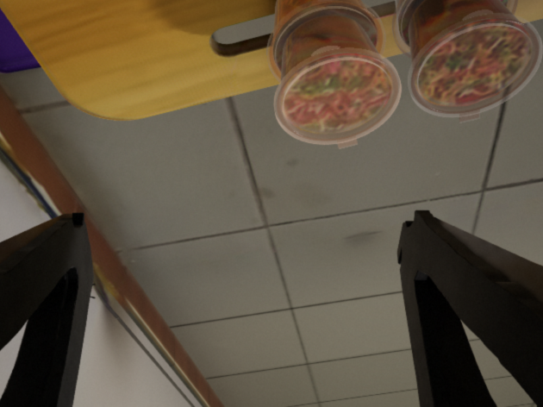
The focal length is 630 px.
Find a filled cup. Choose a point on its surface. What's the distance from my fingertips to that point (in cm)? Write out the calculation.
Where the fingertips would meet: pixel (246, 237), depth ≈ 13.0 cm
Filled cup: pixel (491, 65), depth ≈ 26.1 cm
Ahead = object depth - fingertip depth = 26.1 - 13.0 = 13.1 cm
Right of the fingertips ≈ 10.2 cm
Down from the fingertips ≈ -6.3 cm
Straight-line distance = √(ahead² + right² + down²) = √(13.1² + 10.2² + (-6.3)²) = 17.8 cm
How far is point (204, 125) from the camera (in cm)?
70.6
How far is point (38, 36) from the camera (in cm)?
30.5
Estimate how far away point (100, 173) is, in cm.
76.2
